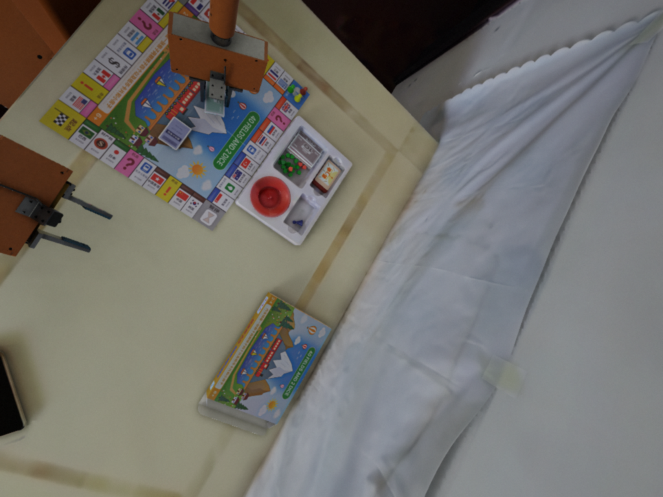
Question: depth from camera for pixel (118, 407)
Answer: Around 69.3 cm.

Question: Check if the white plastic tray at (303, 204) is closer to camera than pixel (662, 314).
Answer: No.

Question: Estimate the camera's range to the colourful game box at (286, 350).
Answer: Around 80.5 cm.

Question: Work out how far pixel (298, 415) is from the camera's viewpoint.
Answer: Around 82.6 cm.

